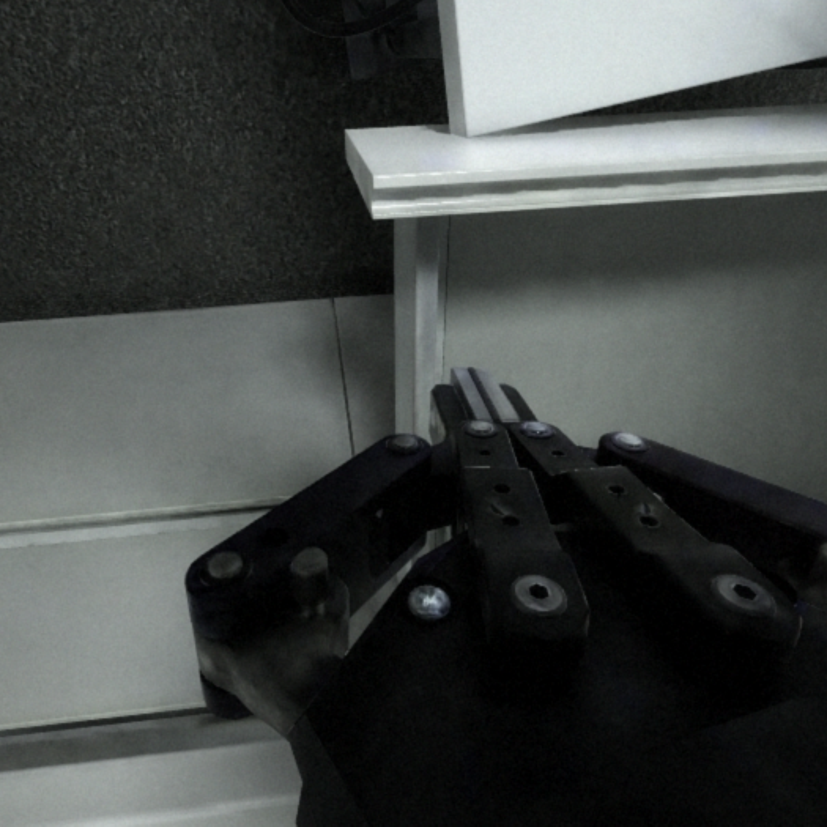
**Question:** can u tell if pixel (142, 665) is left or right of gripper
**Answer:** Left.

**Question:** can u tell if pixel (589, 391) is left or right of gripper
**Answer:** Right.

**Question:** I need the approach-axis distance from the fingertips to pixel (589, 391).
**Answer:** 23.6 cm.

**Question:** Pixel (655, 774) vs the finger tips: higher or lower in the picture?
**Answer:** Lower.

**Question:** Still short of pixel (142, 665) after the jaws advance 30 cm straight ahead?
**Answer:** No.

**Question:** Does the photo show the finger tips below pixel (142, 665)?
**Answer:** No.

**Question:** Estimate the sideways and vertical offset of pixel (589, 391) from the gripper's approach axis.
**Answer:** Right 15.4 cm, down 10.5 cm.

